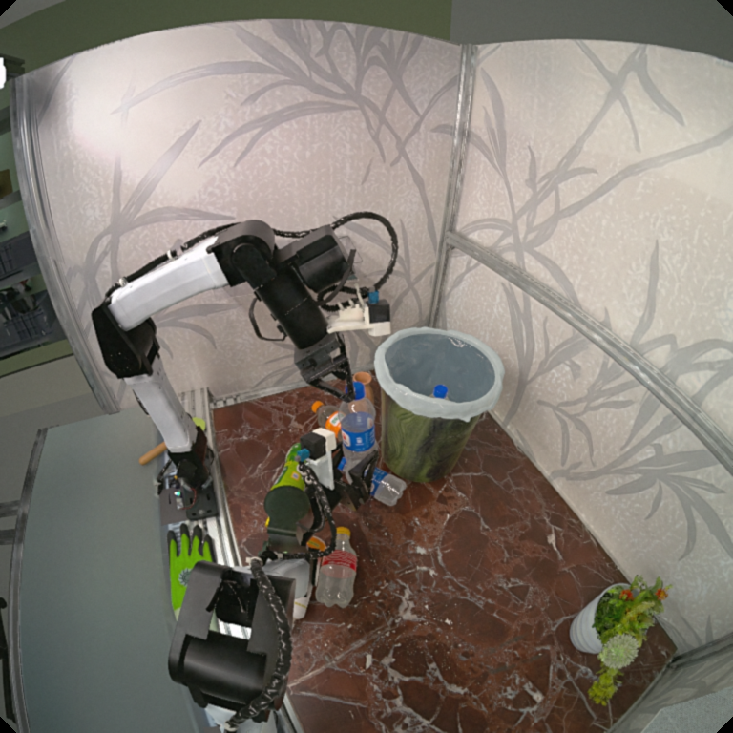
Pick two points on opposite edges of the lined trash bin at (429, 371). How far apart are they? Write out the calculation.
Physical size ≈ 23.5 cm
Opposite edges: (375, 366), (502, 380)
Size in the image = sqrt((502 - 375)^2 + (380 - 366)^2) = 128 px
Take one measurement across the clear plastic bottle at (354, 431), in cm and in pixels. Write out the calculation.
Physical size ≈ 5.3 cm
Opposite edges: (341, 433), (374, 429)
Size in the image = sqrt((374 - 341)^2 + (433 - 429)^2) = 33 px
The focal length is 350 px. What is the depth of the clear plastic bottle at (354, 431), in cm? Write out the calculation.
Depth = focal length * physical size / size in the image = 350 * 5.3 / 33 = 56.2 cm
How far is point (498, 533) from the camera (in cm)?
63.9
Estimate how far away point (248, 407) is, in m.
0.895
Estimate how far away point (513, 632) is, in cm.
46.9
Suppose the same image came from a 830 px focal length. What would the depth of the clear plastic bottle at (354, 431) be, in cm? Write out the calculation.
Depth = focal length * physical size / size in the image = 830 * 5.3 / 33 = 133.3 cm
